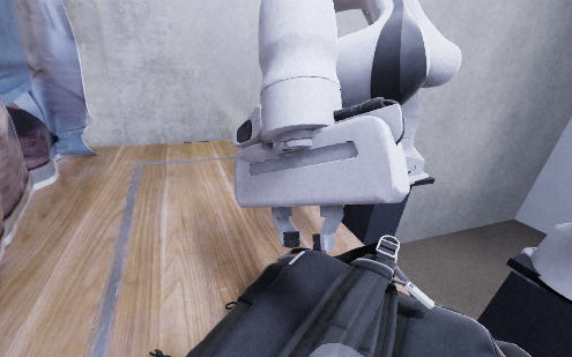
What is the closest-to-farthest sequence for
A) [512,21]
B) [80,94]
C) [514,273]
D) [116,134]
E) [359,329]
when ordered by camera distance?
[359,329] → [514,273] → [80,94] → [116,134] → [512,21]

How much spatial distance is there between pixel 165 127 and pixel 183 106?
113mm

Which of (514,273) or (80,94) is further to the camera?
(80,94)

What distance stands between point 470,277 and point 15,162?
7.429ft

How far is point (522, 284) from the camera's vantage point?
1.620ft

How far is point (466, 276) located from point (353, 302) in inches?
74.33

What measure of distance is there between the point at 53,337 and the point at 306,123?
41.2cm

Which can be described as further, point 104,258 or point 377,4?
point 104,258

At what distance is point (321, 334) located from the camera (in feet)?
0.84

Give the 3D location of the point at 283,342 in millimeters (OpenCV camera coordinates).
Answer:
(-4, 188, 274)

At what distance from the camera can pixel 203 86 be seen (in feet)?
3.33

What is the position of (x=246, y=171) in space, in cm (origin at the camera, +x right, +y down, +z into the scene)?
(-5.2, -0.7, 31.3)

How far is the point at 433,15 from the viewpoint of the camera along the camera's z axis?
1.32 metres

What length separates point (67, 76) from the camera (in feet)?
2.36

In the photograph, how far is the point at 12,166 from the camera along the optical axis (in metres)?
0.42

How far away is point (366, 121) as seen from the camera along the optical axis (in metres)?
0.21

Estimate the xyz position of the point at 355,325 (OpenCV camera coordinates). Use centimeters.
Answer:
(7.2, 15.8, 26.4)

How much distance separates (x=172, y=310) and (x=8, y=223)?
0.38 m

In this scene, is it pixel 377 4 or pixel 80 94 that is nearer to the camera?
pixel 377 4

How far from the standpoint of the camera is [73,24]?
79.1 cm

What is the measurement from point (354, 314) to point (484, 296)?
1.82 metres

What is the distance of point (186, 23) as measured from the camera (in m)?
0.92

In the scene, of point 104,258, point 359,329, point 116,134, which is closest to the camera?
point 359,329
